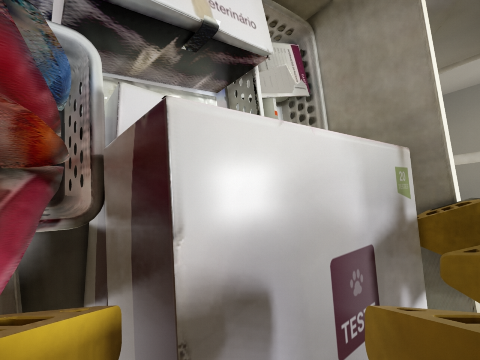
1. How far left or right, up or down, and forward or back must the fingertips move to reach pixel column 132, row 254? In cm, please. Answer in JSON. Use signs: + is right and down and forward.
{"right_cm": -4.6, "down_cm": -0.9, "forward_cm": 3.2}
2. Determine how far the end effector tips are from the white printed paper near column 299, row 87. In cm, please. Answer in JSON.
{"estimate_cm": 32.0}
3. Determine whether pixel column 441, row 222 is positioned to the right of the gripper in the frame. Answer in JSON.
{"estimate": true}
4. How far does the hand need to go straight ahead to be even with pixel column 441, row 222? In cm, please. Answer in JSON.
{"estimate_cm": 14.2}
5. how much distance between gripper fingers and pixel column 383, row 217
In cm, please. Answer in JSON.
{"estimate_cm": 13.2}
